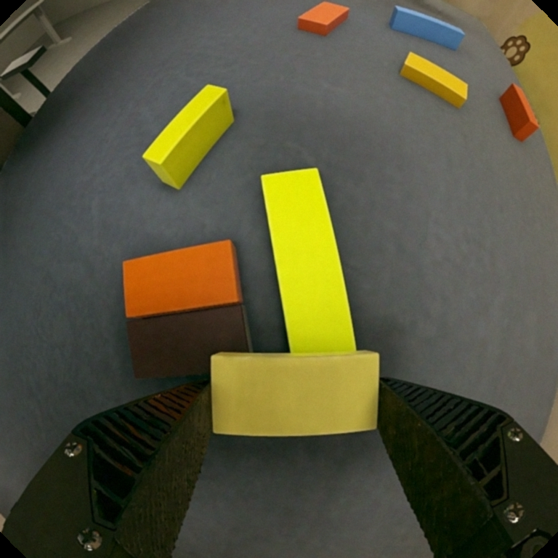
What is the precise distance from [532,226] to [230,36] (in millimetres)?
302

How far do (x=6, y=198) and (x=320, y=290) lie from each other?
0.954 feet

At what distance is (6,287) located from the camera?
0.417ft

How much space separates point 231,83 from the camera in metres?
0.147

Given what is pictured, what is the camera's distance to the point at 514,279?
0.124 metres

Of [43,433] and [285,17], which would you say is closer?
[43,433]

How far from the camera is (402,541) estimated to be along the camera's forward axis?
9.7 cm

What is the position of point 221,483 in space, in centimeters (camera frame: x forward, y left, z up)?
(10.9, 3.2, -11.2)

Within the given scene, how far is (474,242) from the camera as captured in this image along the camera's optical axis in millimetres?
128

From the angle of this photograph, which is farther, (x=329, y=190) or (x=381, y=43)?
(x=381, y=43)

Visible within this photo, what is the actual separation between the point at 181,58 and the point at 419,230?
0.763ft

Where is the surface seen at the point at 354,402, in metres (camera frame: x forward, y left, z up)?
(0.079, -0.026, -0.042)

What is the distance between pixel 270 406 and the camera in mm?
78

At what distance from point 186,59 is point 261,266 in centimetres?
19.5

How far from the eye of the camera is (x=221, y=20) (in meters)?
0.167

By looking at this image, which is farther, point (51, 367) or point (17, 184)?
point (17, 184)

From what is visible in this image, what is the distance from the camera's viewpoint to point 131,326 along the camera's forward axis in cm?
10.9

